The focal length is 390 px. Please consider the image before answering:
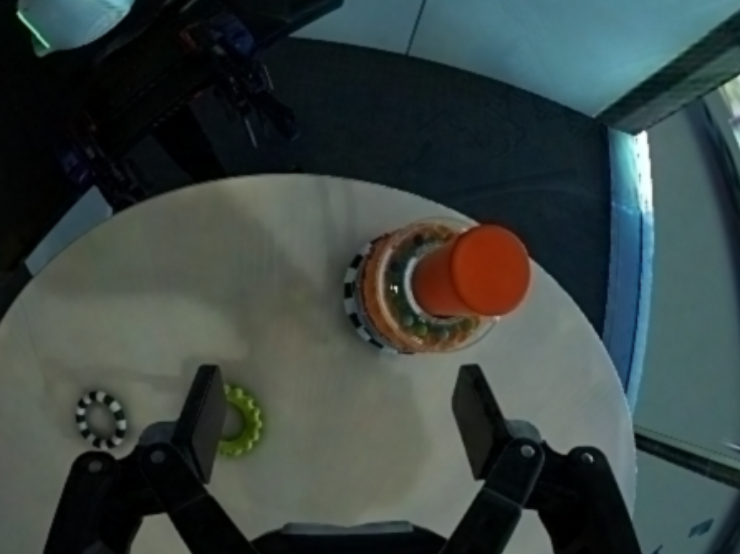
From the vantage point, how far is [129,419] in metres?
0.31

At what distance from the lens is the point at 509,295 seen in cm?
16.2

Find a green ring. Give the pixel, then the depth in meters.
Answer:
[252, 419], 0.313 meters

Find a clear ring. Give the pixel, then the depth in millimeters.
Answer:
(406,316), 219 millimeters

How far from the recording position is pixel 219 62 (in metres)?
0.37

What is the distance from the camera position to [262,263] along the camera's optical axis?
1.111ft

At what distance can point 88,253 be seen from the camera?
31.6cm

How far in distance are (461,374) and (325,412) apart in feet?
0.75

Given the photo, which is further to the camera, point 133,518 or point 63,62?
point 63,62

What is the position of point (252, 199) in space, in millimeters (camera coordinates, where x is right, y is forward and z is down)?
(-107, 343, -73)

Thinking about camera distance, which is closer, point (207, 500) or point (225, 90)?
point (207, 500)

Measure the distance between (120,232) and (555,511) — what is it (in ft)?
1.30

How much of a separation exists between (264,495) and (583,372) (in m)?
0.35

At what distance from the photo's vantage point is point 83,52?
0.34m

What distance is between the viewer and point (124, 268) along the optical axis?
1.051 feet

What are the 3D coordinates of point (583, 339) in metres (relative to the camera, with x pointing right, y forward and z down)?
(0.233, 0.375, 0.062)

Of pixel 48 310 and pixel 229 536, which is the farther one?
pixel 48 310

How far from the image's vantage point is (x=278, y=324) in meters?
0.34
